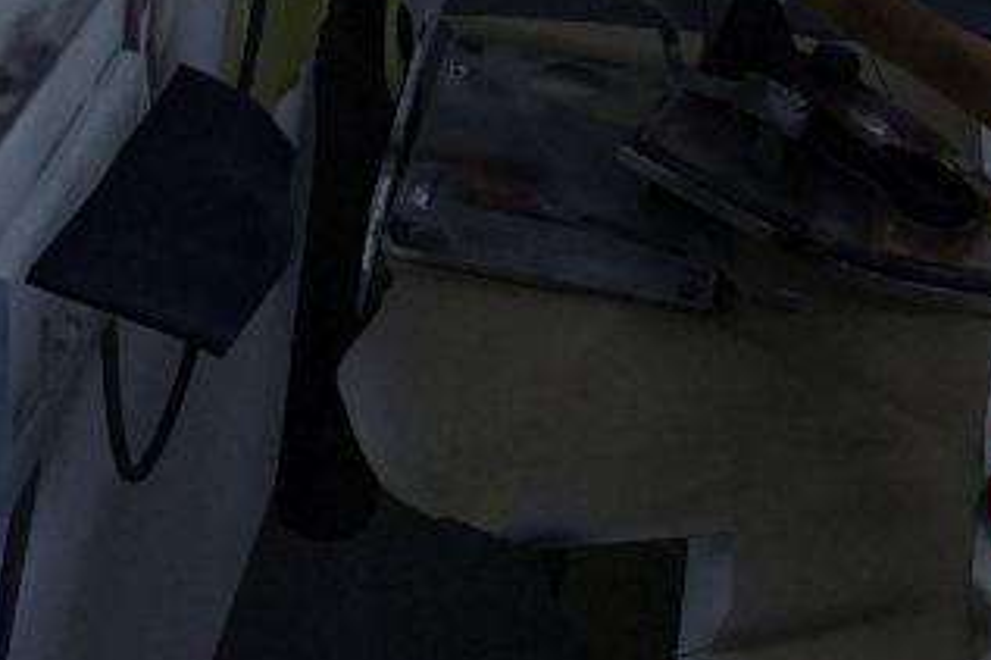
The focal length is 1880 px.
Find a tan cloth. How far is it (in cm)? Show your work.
Pixel: (823, 370)
Edges: (384, 291), (974, 551)
Span in pixels = √((974 - 384)² + (551 - 291)²) = 645 px
Actual span ≈ 28.4 cm
Depth = focal length · actual span / span in pixels = 1880 · 28.4 / 645 = 82.8 cm
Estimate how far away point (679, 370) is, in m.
0.840
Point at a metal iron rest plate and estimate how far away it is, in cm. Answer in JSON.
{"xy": [517, 167], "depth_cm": 95.1}
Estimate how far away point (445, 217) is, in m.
0.910
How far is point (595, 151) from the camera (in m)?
0.970
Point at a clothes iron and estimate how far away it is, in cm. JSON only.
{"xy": [761, 167], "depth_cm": 87.2}
